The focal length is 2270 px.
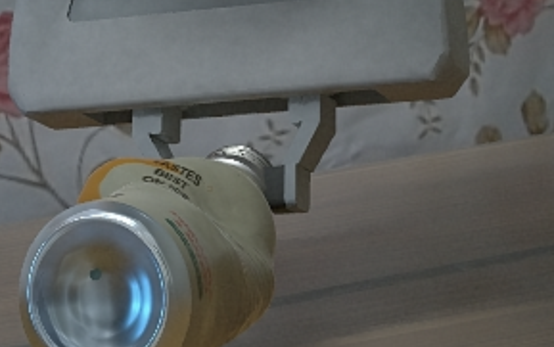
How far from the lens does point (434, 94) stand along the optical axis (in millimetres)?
939

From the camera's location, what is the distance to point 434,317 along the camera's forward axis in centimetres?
98.9

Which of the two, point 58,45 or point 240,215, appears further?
point 58,45

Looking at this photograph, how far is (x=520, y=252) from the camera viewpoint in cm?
108.5

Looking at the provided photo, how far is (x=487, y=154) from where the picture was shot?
1.317m

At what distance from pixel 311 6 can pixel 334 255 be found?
0.206 meters

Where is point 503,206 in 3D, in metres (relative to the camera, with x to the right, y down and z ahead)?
(0.118, 0.017, 1.184)

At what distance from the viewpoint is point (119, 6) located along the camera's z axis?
38.44 inches

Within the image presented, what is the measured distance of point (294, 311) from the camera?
1021 mm

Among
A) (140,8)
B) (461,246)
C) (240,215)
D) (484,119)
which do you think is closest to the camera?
(240,215)

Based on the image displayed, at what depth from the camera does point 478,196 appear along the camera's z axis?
1.212m

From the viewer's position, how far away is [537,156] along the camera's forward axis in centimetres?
129.8

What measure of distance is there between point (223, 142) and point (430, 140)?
13.2 centimetres

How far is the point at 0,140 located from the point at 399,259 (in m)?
0.285

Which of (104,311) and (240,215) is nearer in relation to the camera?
(104,311)

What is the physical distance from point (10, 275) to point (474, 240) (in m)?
0.234

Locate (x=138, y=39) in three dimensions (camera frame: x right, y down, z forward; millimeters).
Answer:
(-59, -57, 967)
